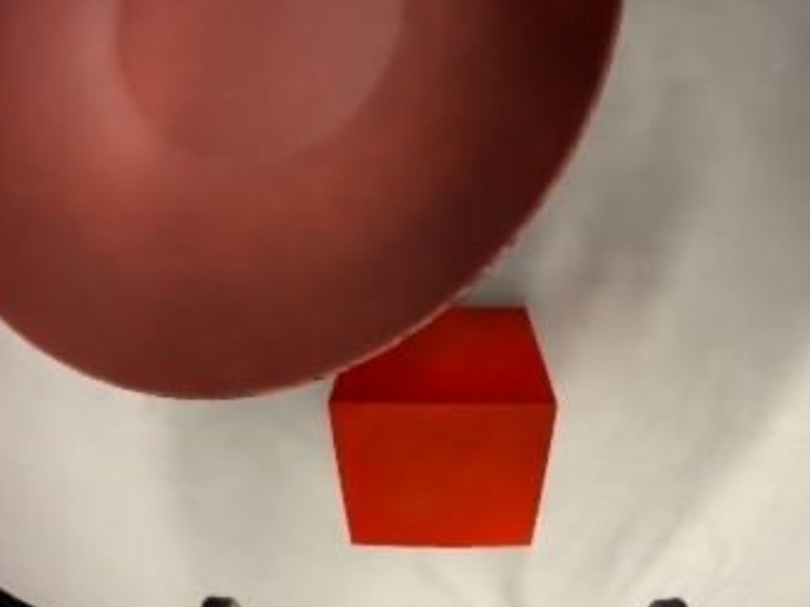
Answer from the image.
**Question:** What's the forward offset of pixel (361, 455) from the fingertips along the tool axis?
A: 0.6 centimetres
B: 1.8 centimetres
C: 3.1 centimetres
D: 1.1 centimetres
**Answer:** C

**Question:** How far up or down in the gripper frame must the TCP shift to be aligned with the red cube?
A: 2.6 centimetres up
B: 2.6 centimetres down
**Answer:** A

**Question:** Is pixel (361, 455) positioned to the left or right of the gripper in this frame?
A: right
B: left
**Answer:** B

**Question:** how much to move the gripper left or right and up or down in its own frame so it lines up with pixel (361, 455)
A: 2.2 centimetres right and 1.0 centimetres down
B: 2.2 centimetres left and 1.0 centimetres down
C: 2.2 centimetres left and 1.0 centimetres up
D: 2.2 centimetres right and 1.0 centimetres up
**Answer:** C

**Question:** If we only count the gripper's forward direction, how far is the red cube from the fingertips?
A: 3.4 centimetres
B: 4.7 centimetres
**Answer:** A

